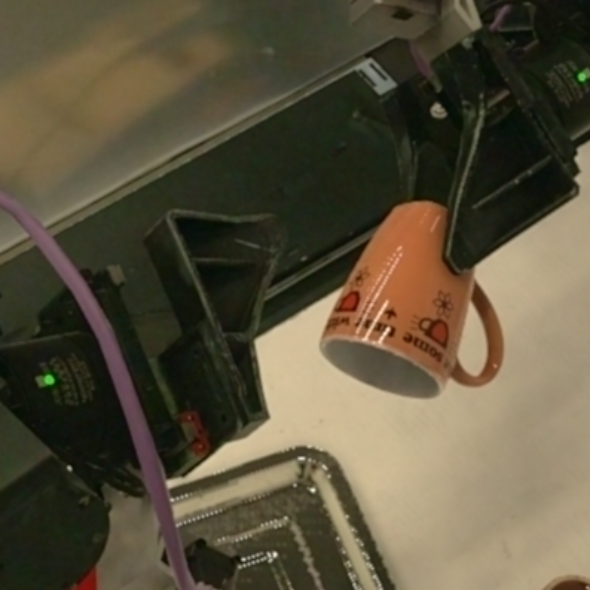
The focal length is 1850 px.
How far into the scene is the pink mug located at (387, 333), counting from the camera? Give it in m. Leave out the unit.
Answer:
0.93
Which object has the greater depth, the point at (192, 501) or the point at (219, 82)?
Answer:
point at (219, 82)
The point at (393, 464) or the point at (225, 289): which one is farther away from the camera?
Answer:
point at (393, 464)
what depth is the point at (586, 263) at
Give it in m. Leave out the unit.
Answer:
1.32
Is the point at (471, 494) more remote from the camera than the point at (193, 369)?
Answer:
Yep.
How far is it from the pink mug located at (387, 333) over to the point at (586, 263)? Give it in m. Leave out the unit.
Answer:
0.42
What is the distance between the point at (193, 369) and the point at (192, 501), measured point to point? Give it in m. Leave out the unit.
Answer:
0.42
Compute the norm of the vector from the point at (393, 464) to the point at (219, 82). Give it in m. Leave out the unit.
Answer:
0.36
